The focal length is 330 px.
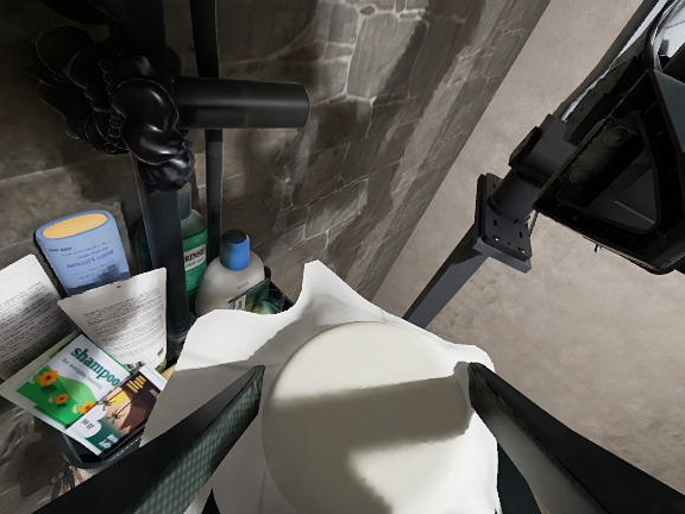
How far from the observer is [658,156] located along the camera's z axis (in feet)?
0.339

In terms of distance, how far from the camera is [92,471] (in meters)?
0.338

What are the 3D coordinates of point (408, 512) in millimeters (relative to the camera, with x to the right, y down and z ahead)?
(14, 53, 66)

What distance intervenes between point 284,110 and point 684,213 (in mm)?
219

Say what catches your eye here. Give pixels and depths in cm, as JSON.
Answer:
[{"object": "brown sachet", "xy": [94, 426], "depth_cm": 33.5}, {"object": "white bottle", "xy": [224, 282], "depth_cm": 40.9}, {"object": "green sachet", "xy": [76, 381], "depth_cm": 31.7}]

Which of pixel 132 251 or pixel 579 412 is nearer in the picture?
pixel 132 251

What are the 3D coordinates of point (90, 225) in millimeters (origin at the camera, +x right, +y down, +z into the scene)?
(-214, -27, 292)

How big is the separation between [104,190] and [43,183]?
0.139 feet

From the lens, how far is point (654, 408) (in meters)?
1.188

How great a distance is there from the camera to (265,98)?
0.224 m

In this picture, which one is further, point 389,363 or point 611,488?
point 389,363

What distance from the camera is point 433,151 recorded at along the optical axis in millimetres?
970

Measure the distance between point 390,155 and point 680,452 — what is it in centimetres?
163.8

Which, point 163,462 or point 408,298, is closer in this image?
point 163,462

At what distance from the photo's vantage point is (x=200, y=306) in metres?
0.431

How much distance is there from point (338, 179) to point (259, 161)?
219 mm

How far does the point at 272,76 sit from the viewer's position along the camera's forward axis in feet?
1.161

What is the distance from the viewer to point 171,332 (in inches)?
16.02
